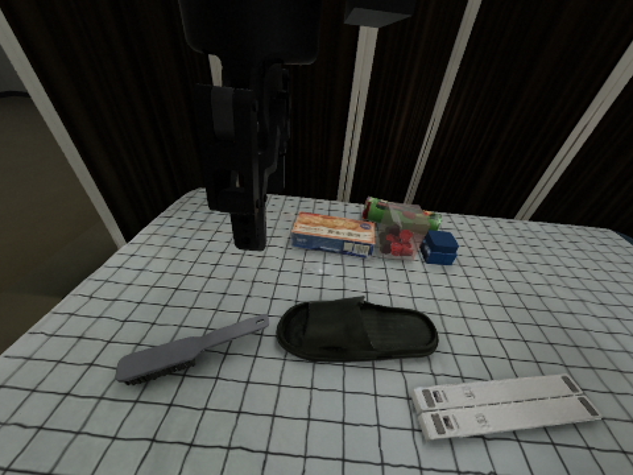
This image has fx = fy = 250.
[request] Estimate the distance between the camera and the dark green slipper at (397, 330). Report lengths in cm. No need to be exact.
[reply] about 43 centimeters
[request] How far off is the long white slab at (563, 399) from whoever took this picture, in cm? No need to be exact.
[reply] about 35 centimeters
[request] Depth estimate for the clear plastic box at (401, 244), please. Report lengths in cm. No need to be exact.
[reply] about 56 centimeters
[request] Of the small blue cube at (433, 251) and the grey brush at (148, 363), which sits deeper in the scene?
[reply] the small blue cube
[request] Is the spot at (542, 190) farther from the camera than the spot at (7, 44), or is it the other way around?
[reply] the spot at (542, 190)
[request] How far from the small blue cube at (433, 251) is the dark green slipper at (397, 330), in cm? No need to be exact.
[reply] about 22 centimeters
[request] How far does the grey brush at (148, 363) sit from the clear plastic box at (401, 244), in cm? No need to be exact.
[reply] about 50 centimeters
[request] Which sits in front relative to the camera, the spot at (458, 126) or the spot at (173, 359)?
[reply] the spot at (173, 359)
